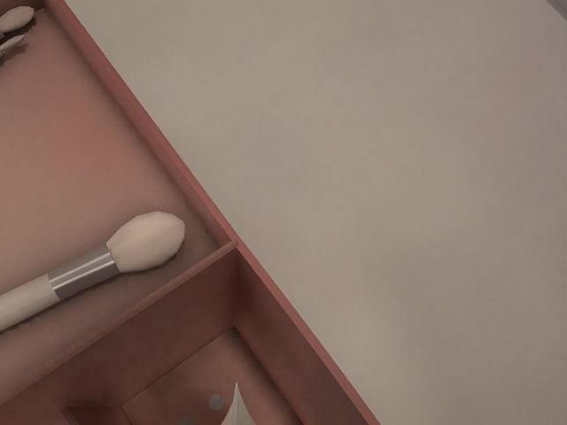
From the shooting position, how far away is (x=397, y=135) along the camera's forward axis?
0.267 meters

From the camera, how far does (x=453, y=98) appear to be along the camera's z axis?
0.907 ft

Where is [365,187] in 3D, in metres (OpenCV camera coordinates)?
(0.037, -0.011, 0.257)

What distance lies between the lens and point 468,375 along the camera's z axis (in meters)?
0.232

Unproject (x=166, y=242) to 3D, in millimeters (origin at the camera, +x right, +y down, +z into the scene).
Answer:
(-28, 7, 137)

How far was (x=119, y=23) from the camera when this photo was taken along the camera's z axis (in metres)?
0.276

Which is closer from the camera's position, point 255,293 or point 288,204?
point 255,293

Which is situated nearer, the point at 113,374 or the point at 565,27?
the point at 113,374

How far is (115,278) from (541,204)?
200 millimetres

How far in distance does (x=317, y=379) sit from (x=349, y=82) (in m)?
0.174

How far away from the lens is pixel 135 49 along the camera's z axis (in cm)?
27.1

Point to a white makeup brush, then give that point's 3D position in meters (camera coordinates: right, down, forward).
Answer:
(119,254), at (-0.039, 0.010, 0.135)

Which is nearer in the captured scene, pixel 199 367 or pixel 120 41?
pixel 199 367

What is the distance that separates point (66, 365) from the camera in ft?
0.381

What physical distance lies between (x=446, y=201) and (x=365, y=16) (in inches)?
4.10

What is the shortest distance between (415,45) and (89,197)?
0.648 ft

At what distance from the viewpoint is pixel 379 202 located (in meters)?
0.255

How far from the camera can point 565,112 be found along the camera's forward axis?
0.279 m
